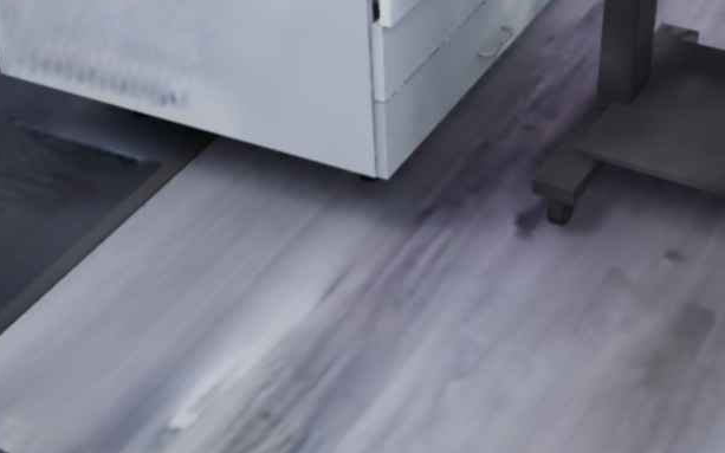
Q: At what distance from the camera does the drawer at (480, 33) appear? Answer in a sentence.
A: I'd say 238 cm.
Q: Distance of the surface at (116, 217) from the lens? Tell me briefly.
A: Around 234 cm.
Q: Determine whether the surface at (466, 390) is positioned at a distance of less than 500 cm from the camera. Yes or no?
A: Yes
